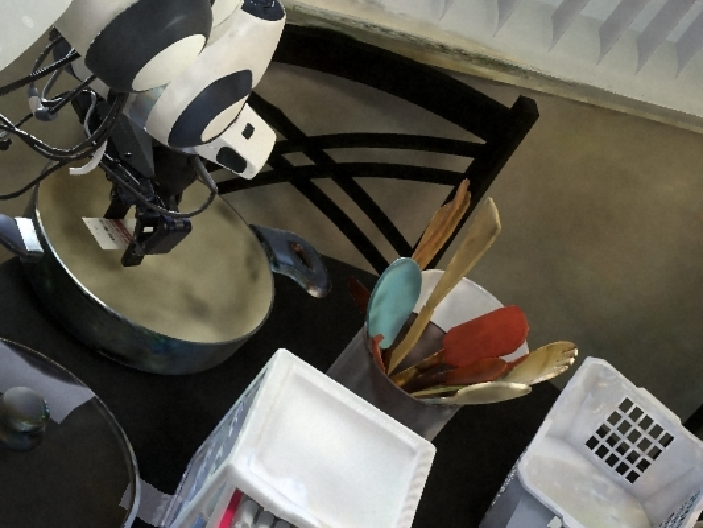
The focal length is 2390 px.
depth from camera for the white plastic basket at (534,516)
~2.43 m
How much further away from here is the spot at pixel (369,115) than the white card at (114,236)?
~0.56 m
For the log: distance between the turquoise spoon at (387,302) and the white plastic basket at (534,516)?
~0.29 m
When you look at this picture and think about how far things are from the camera, which would you say is nearer, the turquoise spoon at (387,302) or the black chair at (488,161)?
the turquoise spoon
camera to the wooden spatula at (454,275) distance pls
~2.41 m
What is the depth value of the glass pan lid at (32,493)?
~2.16 m
What depth would a depth sensor at the camera report for the spot at pixel (608,322)?
~3.46 m
I'd like the distance from the camera to the spot at pixel (21,277).
~2.39 m
